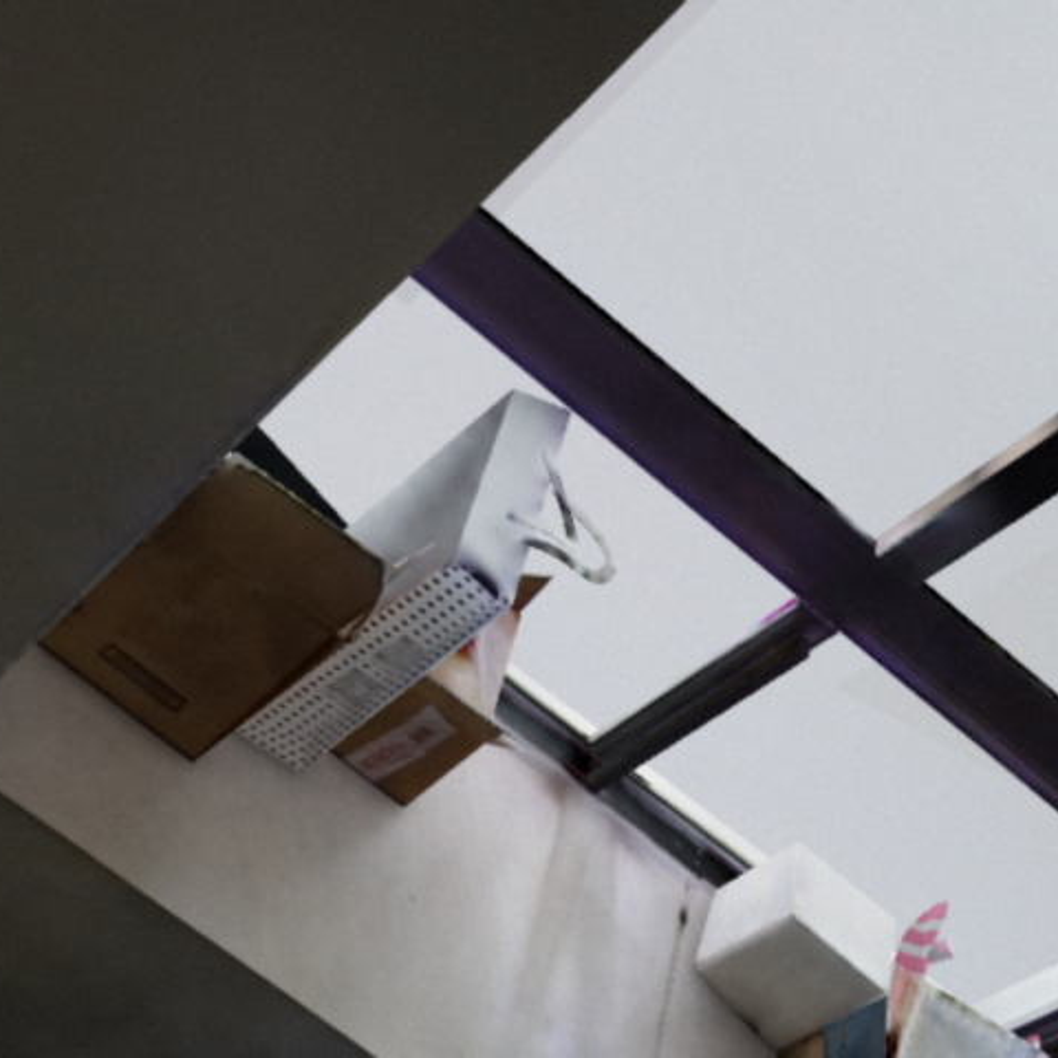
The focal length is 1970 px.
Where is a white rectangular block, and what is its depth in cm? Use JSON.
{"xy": [770, 948], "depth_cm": 241.4}
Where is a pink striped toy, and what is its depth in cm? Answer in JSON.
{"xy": [918, 946], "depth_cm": 248.8}
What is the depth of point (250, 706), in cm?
208.3
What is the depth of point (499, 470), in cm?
209.8
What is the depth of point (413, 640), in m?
2.06
